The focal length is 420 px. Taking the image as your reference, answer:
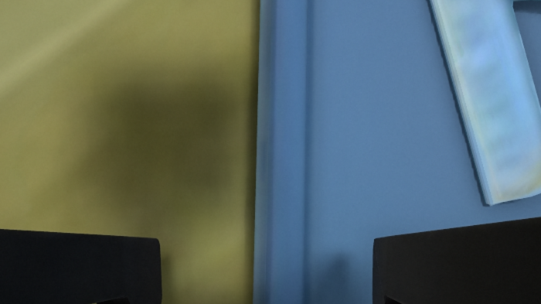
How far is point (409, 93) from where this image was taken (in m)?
0.116

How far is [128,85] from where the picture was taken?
12.7 cm

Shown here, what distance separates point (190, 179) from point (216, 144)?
1.3cm

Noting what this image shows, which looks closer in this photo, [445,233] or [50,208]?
[445,233]

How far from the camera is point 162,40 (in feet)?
0.416

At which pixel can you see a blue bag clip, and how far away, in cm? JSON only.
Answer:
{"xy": [515, 142], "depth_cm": 10.5}

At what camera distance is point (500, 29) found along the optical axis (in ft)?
0.347

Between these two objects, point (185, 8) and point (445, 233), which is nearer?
point (445, 233)

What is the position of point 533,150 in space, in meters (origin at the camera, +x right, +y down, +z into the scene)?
(0.070, 0.000, 0.103)

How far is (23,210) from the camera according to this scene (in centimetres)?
12.8

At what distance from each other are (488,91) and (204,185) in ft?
0.275

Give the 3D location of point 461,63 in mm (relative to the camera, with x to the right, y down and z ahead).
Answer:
(53, -25, 110)

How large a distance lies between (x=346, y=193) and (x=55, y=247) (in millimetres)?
77

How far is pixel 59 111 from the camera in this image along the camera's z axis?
5.06 inches

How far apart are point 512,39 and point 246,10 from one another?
0.248 feet

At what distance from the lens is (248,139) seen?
0.123 metres

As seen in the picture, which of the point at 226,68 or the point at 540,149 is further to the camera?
the point at 226,68

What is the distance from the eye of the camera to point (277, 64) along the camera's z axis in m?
0.091
